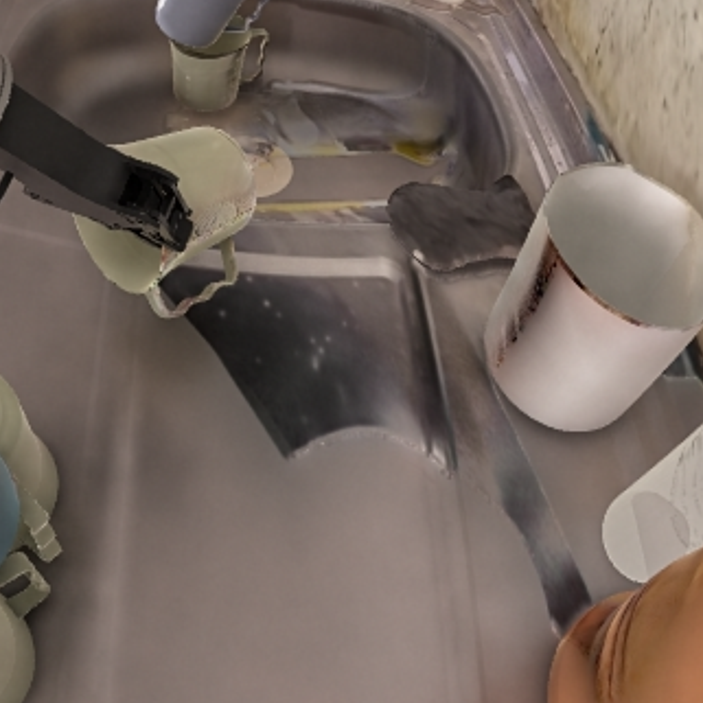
Input: Going by depth from the camera, is pixel [42, 29] the nearer one relative to the orange-brown container located at [642, 680]?
Output: Nope.
Input: please estimate depth for pixel [110, 82]
I need it in cm. Reply in plain English.
Output: Close to 74.2 cm.
Input: Let me check the distance from the orange-brown container located at [642, 680] to pixel [441, 93]. I need it in cm. Reply in plain English.
Output: About 62.9 cm apart.
Input: what is distance of pixel [390, 298] to the camera
I need it in cm. Reply in plain English.
Output: Close to 52.4 cm.
Input: Estimate depth: pixel [134, 474]. I need it in cm. Reply in plain English.
Output: Estimated at 41.3 cm.
Input: What's the range from the camera to pixel [255, 629] (cm)? Reply in plain English.
Output: About 38.2 cm from the camera.
Input: Let me know the depth of pixel [441, 93]. I need it in cm. Reply in plain English.
Output: It's 77.7 cm away.
Input: How far does pixel [618, 662] lie from the point of view of this shot (cm)? Reply in plain English.
Output: About 33.5 cm.
